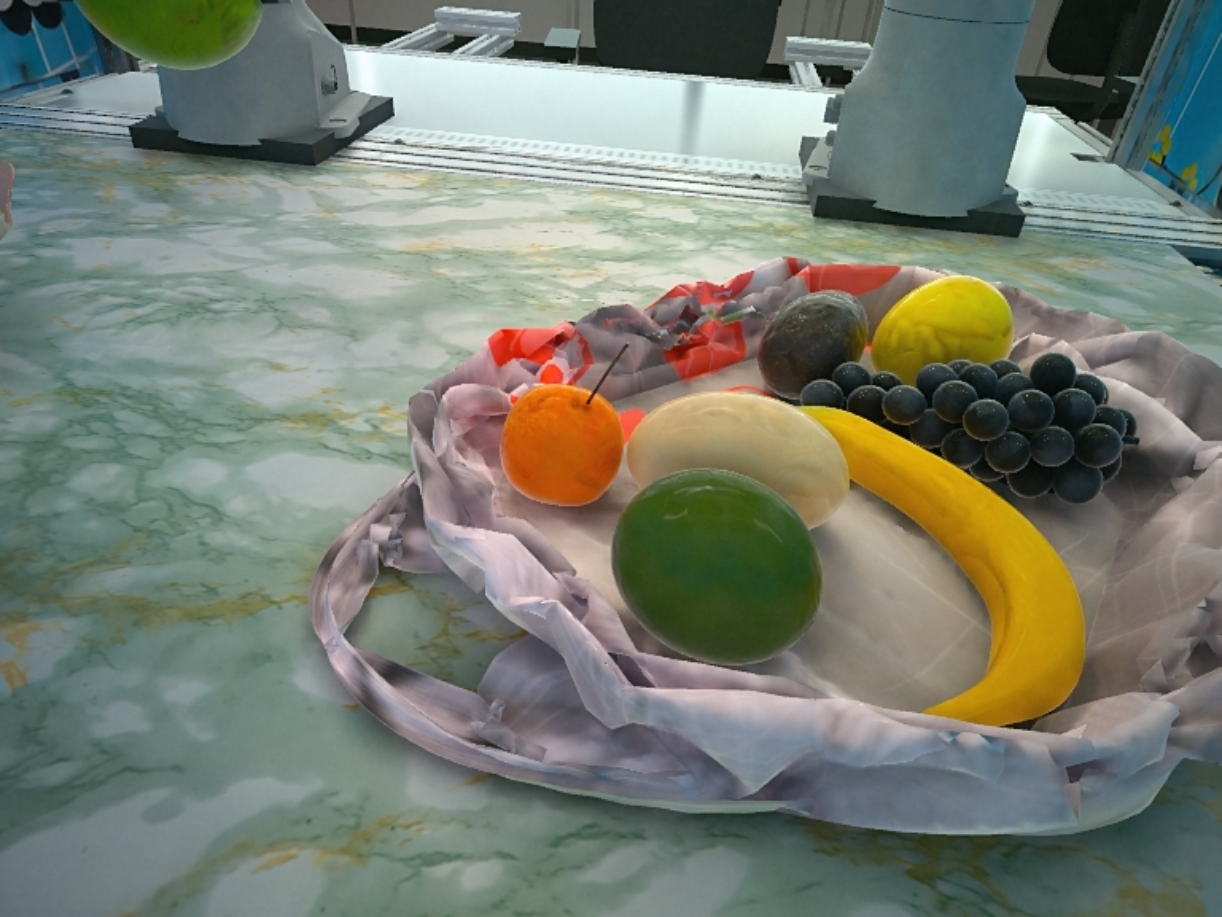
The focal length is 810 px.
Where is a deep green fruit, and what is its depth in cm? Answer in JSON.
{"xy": [742, 600], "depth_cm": 25.5}
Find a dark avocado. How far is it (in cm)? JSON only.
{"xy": [818, 320], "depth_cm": 40.6}
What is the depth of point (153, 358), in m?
0.43
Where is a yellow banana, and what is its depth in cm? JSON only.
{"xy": [1052, 664], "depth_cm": 26.1}
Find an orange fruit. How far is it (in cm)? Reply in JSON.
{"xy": [567, 422], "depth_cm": 32.2}
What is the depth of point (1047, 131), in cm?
102.2
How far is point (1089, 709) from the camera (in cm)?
24.2
